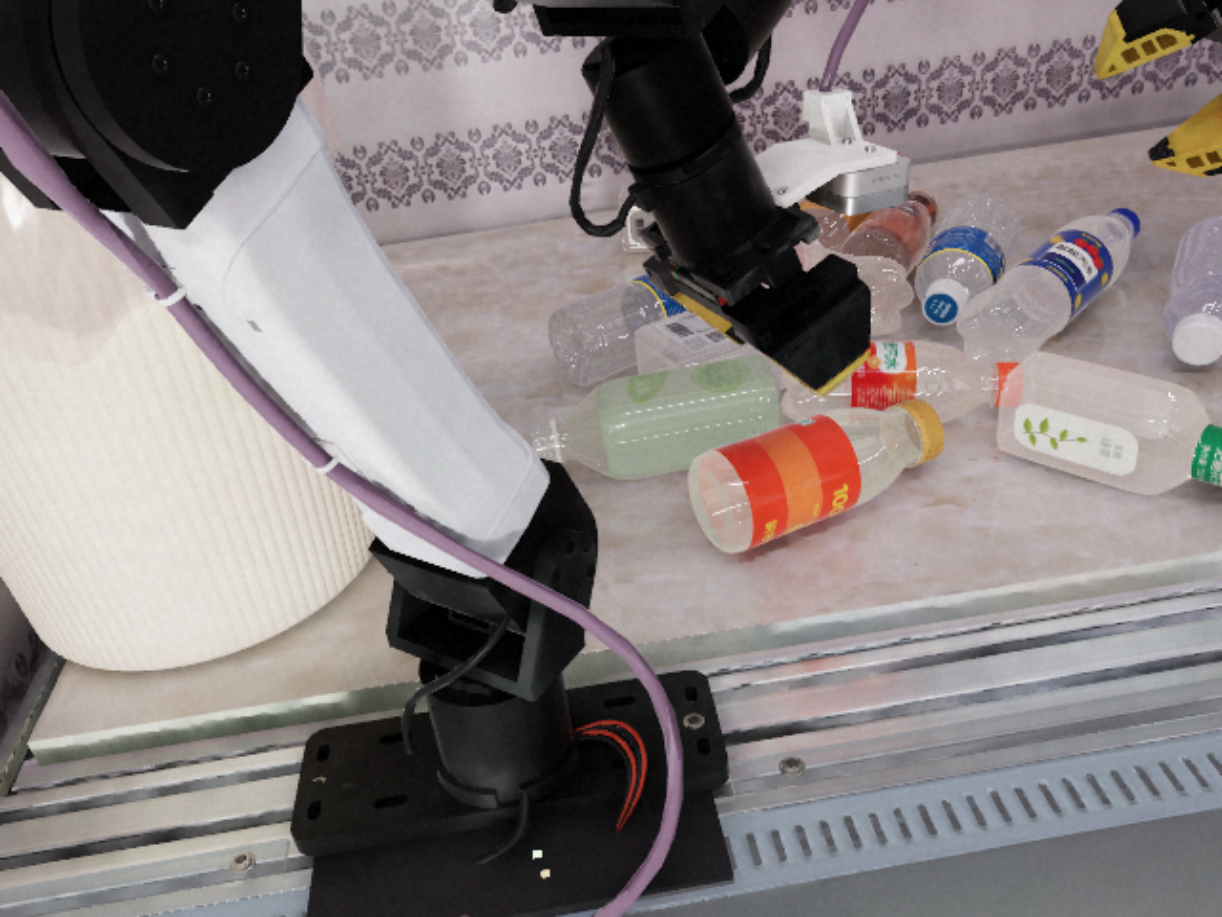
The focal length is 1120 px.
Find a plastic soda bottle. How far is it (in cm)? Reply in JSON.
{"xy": [1075, 256], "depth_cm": 82.5}
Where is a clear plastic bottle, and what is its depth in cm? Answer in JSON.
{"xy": [1175, 442], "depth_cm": 62.9}
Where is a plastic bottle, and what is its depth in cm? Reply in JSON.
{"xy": [863, 446], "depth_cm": 65.1}
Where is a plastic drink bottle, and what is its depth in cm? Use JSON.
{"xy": [980, 243], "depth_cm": 85.6}
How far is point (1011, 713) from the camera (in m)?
0.53
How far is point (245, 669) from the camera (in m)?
0.63
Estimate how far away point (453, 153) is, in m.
1.17
